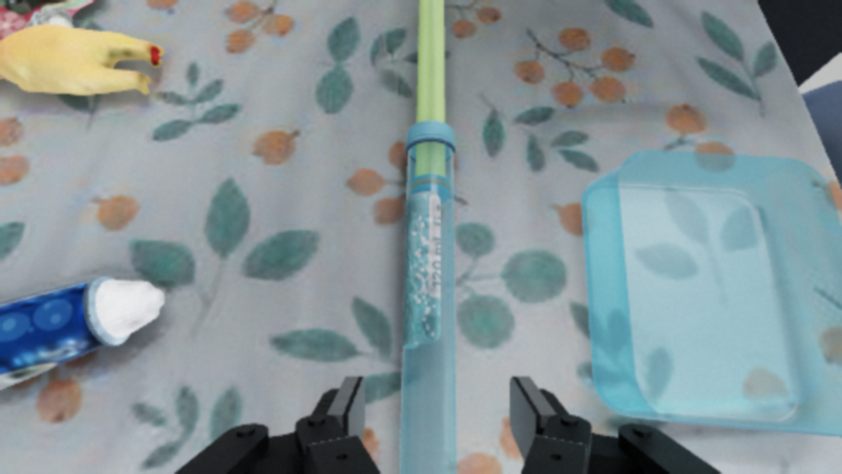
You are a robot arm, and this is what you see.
Question: Exercise: find the lateral displacement from the fingertips to the clear blue plastic box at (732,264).
Answer: Something like 17.4 cm right.

Question: I need to point straight at the spot at (481,219). How much left/right, how much up/down?
Answer: Move 3.0 cm right and 6.9 cm up to align with the spot at (481,219).

Question: If I'm looking through this camera, how far away is the clear blue plastic box?
Answer: It's 26.2 cm away.

Question: fingertips—the yellow rubber chicken toy near (63,63) distance?
Answer: Close to 29.3 cm.

Question: Say the move that gets the fingers lined up with the spot at (208,274).
Answer: Approximately 12.8 cm left and 3.8 cm up.

Question: tool tip to the blue green toy tube near (436,278), distance please
Answer: It measures 7.0 cm.

Question: How much farther forward along the tool axis is the spot at (208,274) than the fingertips?
Answer: Around 8.9 cm forward.

Question: on the wrist cam picture how far up or down is the clear blue plastic box from where the fingers aim
Answer: Roughly 4.3 cm up.

